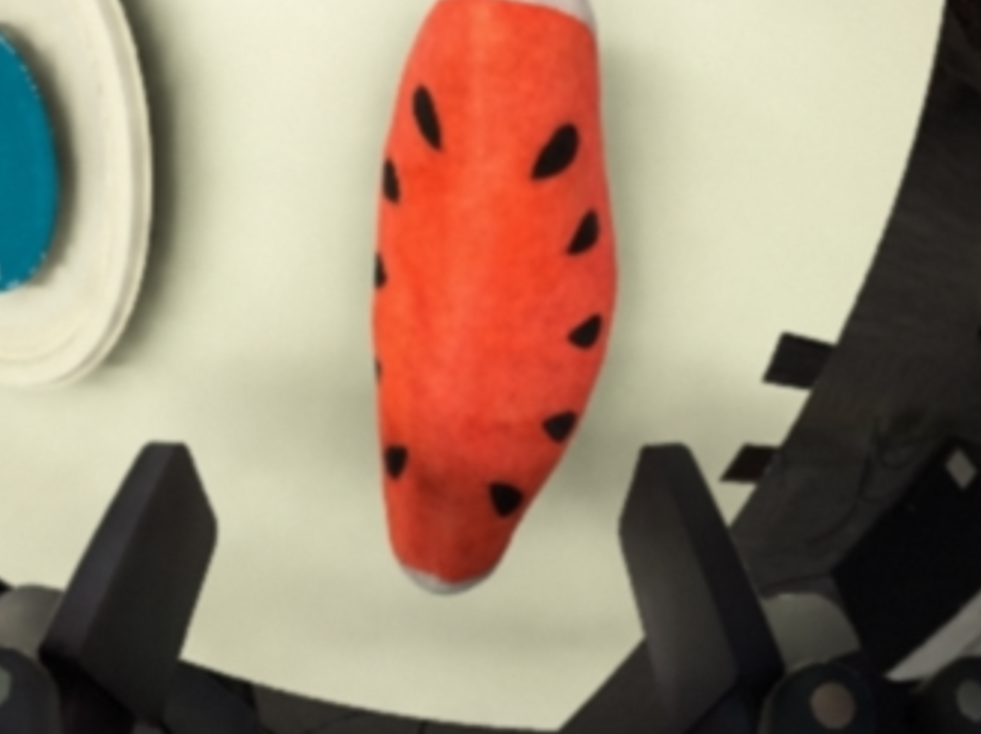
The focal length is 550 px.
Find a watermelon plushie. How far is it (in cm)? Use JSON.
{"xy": [524, 322], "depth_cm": 10.3}
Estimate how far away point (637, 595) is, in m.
0.070
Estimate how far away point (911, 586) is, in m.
1.006
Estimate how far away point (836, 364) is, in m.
0.984
